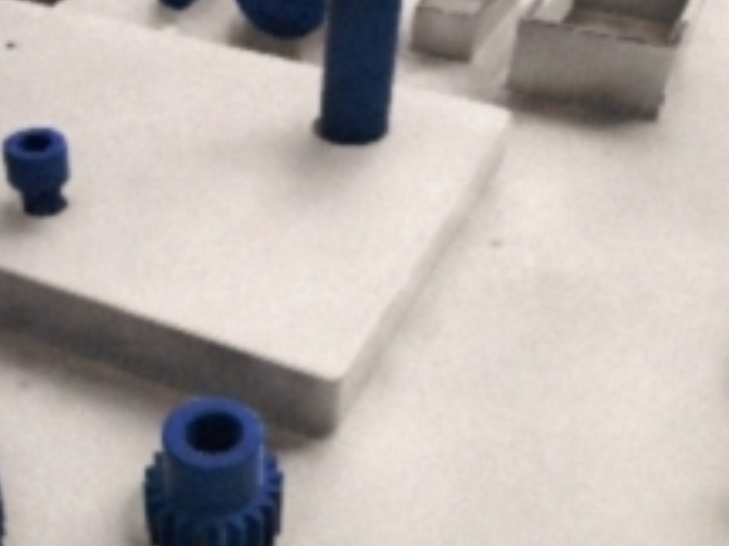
how far between the small blue fastener at pixel column 35, row 163 and the small blue gear at pixel column 217, row 463 -> 3.2 inches
Distance, point column 545, row 237 to point column 312, row 281? -> 2.6 inches
Tell me the distance from the camera to the small blue gear at pixel column 217, row 463. -> 5.7 inches
Tell me the distance between point column 619, row 466 and point column 21, row 369. -> 4.3 inches
